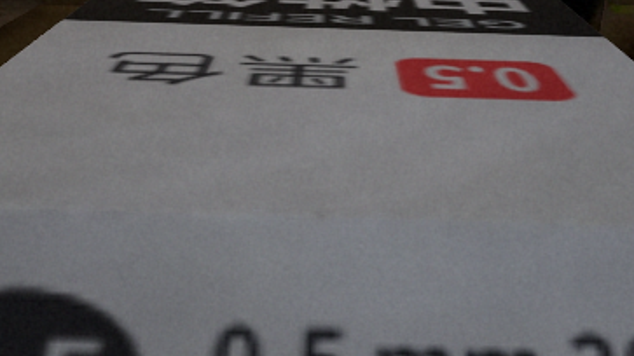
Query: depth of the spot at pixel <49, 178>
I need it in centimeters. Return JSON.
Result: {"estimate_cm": 4.6}
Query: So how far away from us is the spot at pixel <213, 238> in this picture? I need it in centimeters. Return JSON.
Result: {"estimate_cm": 4.2}
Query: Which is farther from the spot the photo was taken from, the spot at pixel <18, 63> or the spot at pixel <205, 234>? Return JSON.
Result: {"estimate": "spot at pixel <18, 63>"}
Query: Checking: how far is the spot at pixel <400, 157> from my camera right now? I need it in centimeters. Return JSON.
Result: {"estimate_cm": 5.0}
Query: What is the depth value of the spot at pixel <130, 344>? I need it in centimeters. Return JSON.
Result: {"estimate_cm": 4.1}
